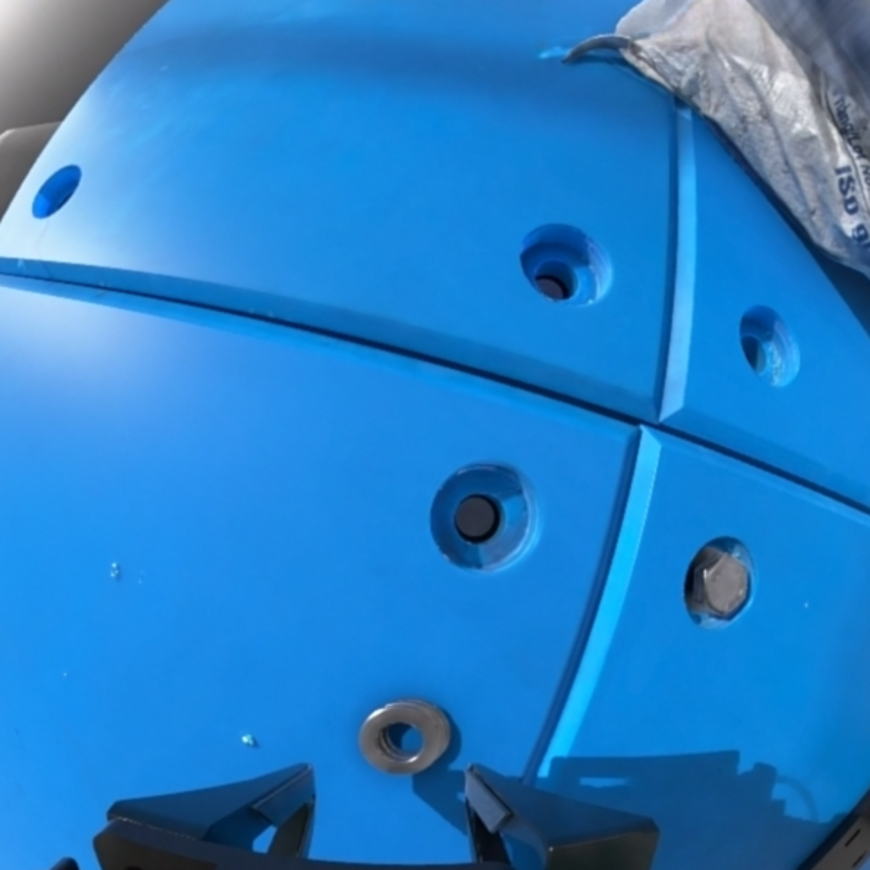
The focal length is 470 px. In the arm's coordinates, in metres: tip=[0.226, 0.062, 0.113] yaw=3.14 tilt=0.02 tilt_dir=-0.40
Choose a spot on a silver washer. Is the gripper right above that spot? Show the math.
Silver washer: at (371, 733)
Spot straight below the gripper: (398, 738)
Offset right in the image ≈ -0.009 m
Offset up in the image ≈ 0.007 m
Image right, in the arm's axes = (cos(yaw), sin(yaw)) = (cos(3.14), sin(3.14)) = (-1.000, 0.002)
Image up, in the arm's axes = (-sin(yaw), cos(yaw)) = (-0.002, -1.000)
Move = offset right × image right + offset up × image up = -0.009 × (-1.000, 0.002) + 0.007 × (-0.002, -1.000) = (0.009, -0.007) m
Target = tip + move = (0.226, 0.062) + (0.009, -0.007) = (0.235, 0.055) m
Length of the move = √(0.009² + (-0.007)²) = 0.011 m
Lined up (within 0.02 m)? 0.011 < 0.02, so yes
